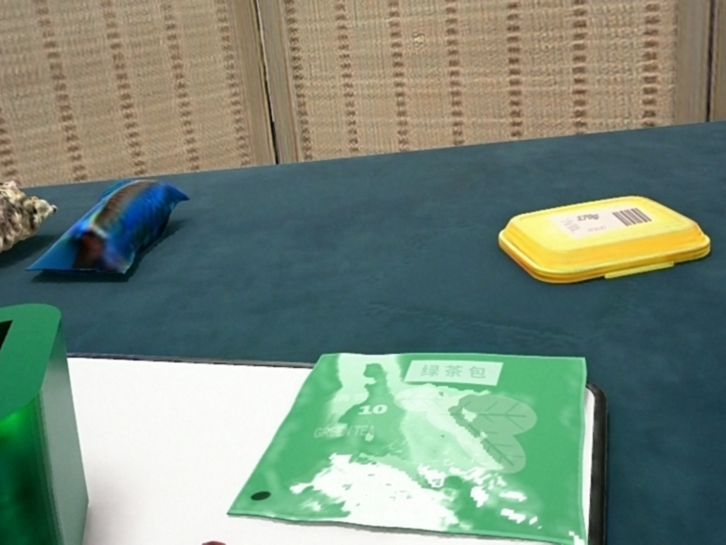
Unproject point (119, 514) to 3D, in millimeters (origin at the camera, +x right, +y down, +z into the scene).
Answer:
(-70, 69, 237)

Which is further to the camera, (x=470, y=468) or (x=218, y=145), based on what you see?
(x=218, y=145)

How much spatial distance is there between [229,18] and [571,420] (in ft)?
2.484

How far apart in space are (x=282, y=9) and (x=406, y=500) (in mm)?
771

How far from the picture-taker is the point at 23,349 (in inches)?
7.93

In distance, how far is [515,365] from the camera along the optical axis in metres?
0.277

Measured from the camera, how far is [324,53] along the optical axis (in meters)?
0.903

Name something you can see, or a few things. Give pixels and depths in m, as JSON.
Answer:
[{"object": "blue packet", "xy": [122, 227], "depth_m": 0.451}, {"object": "green packet", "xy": [472, 467], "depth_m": 0.232}]

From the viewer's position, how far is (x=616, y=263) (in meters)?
0.368

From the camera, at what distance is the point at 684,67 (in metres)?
0.717

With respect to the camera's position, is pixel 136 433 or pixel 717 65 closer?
pixel 136 433

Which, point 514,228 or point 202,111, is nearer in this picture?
point 514,228

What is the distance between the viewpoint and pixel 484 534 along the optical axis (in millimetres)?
211

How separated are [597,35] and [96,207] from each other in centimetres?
49.5

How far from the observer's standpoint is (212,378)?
0.307 meters

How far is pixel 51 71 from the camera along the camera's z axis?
0.795 metres

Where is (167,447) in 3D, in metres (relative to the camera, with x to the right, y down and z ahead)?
(-0.063, 0.056, 0.267)

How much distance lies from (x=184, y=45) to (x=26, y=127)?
0.187m
